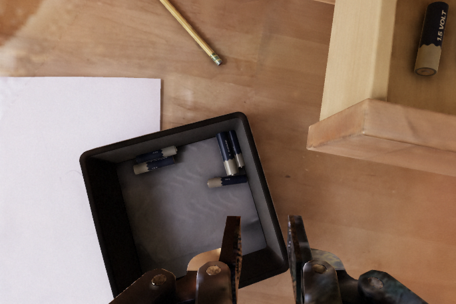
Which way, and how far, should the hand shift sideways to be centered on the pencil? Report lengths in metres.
Left by 0.098 meters.
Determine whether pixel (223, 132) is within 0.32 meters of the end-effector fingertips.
Yes.
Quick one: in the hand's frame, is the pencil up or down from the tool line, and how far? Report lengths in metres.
Up by 0.126 meters.
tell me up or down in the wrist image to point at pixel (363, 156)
Up.
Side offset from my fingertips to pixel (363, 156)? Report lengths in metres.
Right by 0.066 meters.
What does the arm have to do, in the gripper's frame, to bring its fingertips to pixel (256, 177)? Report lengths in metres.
Left by 0.003 meters / down by 0.039 meters / forward by 0.158 meters.
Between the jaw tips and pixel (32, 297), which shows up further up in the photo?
The jaw tips.
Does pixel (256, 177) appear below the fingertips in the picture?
No.
